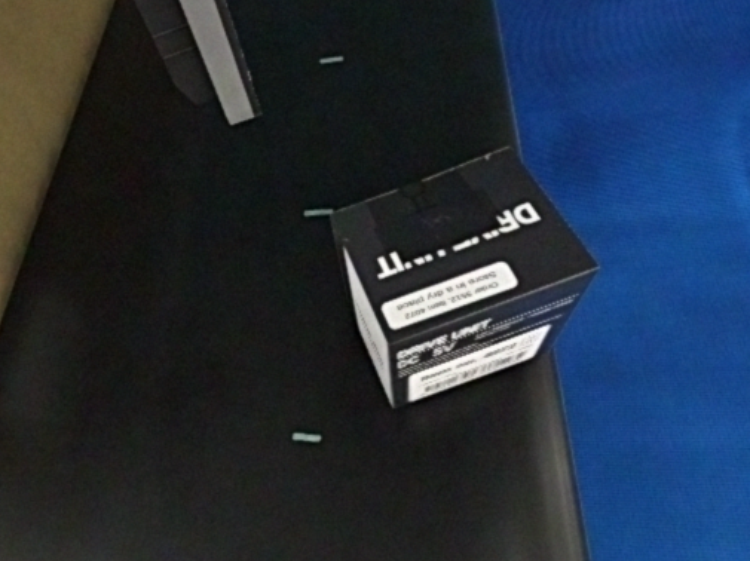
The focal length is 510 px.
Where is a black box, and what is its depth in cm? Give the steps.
Pixel: (461, 266)
Edges: (353, 314), (574, 232)
Apparent size = sqrt((574 - 353)^2 + (314 - 232)^2) = 236 px
True size: about 6.7 cm
Depth = focal length * true size / apparent size = 510 * 6.7 / 236 = 14.5 cm
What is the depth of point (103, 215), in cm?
24.5
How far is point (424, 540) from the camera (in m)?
0.157
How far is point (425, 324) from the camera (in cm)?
13.1
